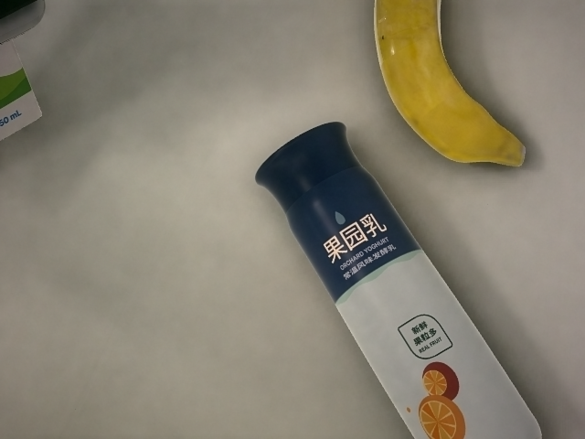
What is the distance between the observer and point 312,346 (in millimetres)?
660

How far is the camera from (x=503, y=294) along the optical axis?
2.134ft

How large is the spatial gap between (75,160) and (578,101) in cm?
25.1

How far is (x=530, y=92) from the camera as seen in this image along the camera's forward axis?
2.188 feet

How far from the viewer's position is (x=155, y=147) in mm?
691

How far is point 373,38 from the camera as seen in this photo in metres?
0.684

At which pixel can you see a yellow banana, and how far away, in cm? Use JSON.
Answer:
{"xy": [416, 50], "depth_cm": 64.6}

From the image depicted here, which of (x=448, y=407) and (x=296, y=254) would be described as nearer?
(x=448, y=407)

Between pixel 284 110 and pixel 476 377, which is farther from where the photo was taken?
pixel 284 110

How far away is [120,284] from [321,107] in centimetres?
13.2

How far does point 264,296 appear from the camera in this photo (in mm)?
668

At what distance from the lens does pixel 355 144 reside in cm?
67.5

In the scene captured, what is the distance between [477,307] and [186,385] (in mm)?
145

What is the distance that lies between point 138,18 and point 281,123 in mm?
94

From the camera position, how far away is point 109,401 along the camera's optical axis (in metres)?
0.670

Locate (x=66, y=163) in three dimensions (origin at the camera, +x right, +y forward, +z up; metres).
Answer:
(-0.114, 0.696, 0.028)

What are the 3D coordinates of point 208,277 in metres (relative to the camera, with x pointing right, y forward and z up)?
(-0.041, 0.674, -0.028)
